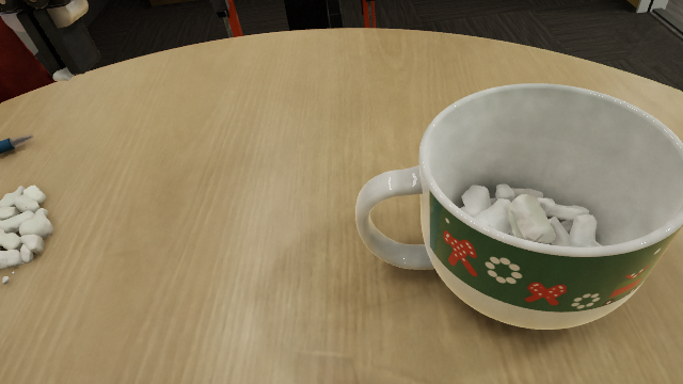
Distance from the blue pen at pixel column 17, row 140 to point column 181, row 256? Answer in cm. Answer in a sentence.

My estimate is 24.0 centimeters.

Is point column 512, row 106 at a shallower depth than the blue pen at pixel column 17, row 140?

Yes

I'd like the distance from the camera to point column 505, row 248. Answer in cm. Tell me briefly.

About 18.4 centimeters from the camera.

